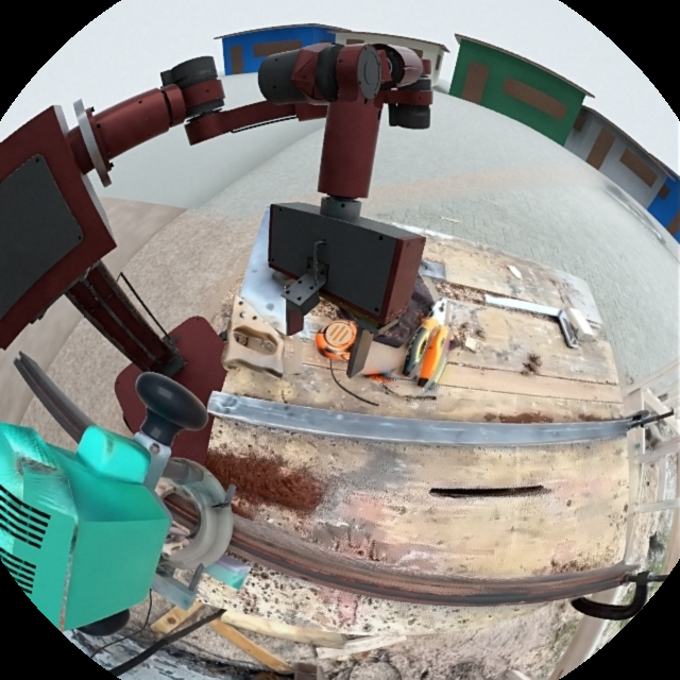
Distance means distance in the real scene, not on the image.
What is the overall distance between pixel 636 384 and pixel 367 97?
1.960 meters

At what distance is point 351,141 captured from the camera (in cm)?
18.3

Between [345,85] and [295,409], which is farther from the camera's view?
[295,409]

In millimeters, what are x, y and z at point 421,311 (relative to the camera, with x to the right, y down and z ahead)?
(153, -53, 510)

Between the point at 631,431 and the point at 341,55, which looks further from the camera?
the point at 631,431

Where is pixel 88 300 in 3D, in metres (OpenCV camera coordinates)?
(-0.725, -0.115, 0.568)

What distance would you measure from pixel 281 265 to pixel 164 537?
0.288 meters

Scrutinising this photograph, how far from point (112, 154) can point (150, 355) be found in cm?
77.2

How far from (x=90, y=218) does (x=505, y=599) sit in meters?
0.827

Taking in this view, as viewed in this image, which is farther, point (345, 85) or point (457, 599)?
point (457, 599)

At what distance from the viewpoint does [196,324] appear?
1.103 m

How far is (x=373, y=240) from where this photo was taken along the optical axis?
20.5 centimetres

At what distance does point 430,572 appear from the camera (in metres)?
0.289

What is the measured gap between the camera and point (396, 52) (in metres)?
0.206

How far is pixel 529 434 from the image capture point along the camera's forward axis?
390mm

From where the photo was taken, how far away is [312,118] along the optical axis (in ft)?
1.250

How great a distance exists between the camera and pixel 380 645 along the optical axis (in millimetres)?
682
